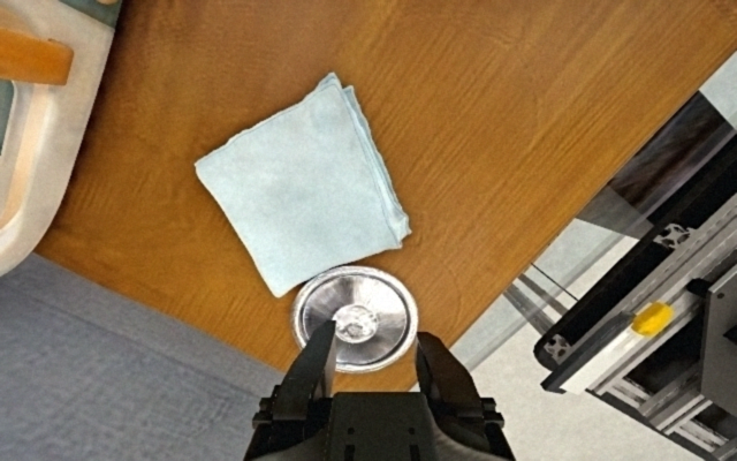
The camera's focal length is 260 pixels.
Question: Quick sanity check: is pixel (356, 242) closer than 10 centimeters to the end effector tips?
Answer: yes

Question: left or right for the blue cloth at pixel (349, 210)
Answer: left

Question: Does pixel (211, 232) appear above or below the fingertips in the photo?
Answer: above

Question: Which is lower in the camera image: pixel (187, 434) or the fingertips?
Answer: pixel (187, 434)

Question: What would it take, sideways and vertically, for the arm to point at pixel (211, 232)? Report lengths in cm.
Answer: 11.4 centimeters to the left / 5.1 centimeters up

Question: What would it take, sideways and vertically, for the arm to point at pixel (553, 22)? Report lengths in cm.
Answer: 10.1 centimeters to the right / 17.6 centimeters up

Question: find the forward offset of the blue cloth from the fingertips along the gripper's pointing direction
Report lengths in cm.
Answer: roughly 4.1 centimeters

